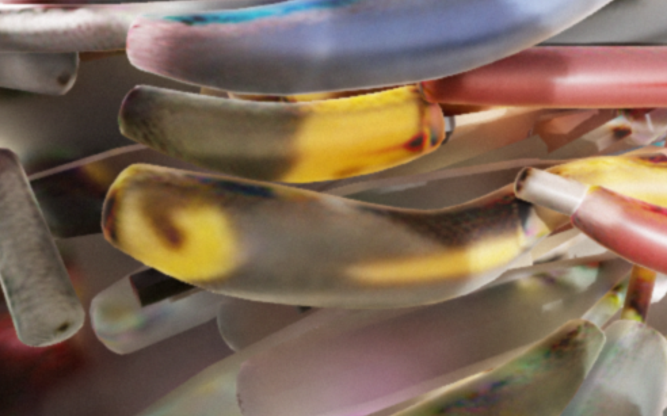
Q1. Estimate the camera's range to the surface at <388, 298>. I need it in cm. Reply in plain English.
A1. Roughly 19.2cm from the viewpoint.

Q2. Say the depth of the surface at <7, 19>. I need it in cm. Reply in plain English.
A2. 18.5cm or so.

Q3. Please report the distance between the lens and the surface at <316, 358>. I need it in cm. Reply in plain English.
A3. It's roughly 20.2cm from the lens.

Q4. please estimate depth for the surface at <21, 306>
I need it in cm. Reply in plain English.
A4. 19.4cm.

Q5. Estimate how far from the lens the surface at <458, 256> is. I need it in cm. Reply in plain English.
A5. The depth is 19.4cm.

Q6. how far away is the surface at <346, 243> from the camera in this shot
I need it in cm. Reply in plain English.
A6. It's 18.6cm away.

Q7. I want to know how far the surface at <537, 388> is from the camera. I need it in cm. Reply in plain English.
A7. It's roughly 18.7cm from the lens.

